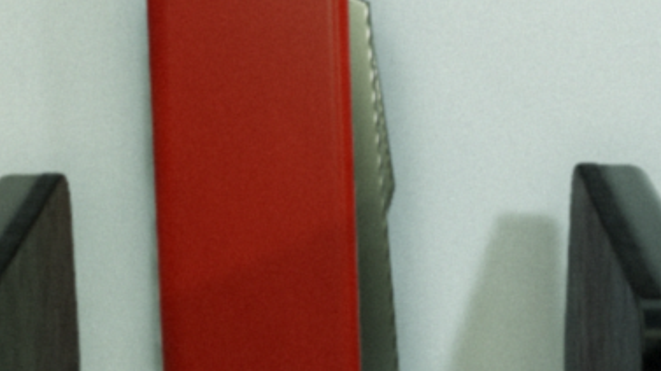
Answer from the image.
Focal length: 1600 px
What is the Euclidean distance between point (523, 139) and the red pocket knife at (300, 275)?

~30 mm

What is the Euclidean distance between point (146, 130) and point (369, 364)?

~34 mm

What is the Euclidean distance between point (539, 212) and point (447, 256)?

~10 mm

What is the Euclidean distance between point (132, 182) and point (35, 27)?

~19 mm

How far is the red pocket knife at (300, 275) from where the picture was taken?

Around 151 mm.

